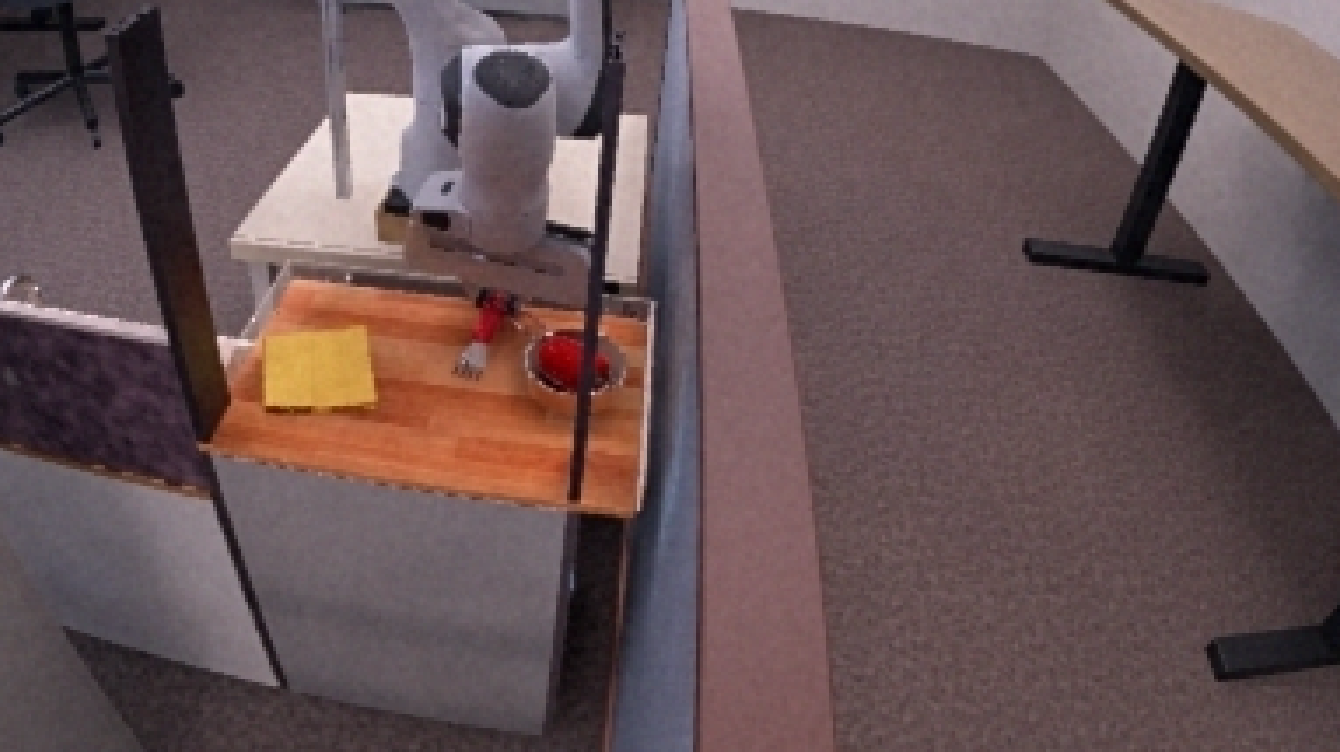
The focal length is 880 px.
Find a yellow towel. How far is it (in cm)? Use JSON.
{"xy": [327, 369], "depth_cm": 85.6}
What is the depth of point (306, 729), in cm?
99.4
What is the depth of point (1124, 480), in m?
1.38
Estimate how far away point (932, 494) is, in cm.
136.9
